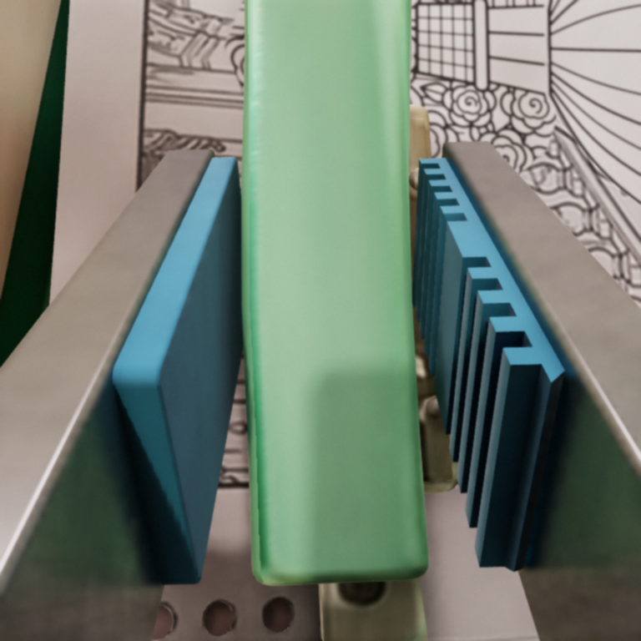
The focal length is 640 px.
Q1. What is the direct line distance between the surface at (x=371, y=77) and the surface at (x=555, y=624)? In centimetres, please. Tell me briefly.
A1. Around 5.3 centimetres.

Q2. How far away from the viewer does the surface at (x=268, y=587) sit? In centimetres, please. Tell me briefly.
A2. Looks like 10.5 centimetres.

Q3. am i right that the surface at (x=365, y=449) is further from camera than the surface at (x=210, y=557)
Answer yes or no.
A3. no

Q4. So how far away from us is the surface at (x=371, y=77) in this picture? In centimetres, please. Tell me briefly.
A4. Estimated at 6.8 centimetres.

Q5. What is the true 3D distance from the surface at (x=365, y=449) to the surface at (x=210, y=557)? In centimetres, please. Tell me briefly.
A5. Around 5.5 centimetres.

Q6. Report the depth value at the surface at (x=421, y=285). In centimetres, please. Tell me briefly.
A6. Somewhere near 8.1 centimetres.

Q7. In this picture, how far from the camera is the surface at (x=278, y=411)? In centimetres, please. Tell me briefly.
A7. 6.3 centimetres.

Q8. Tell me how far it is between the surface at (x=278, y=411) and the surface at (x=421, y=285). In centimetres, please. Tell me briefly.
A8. Straight line: 2.8 centimetres.

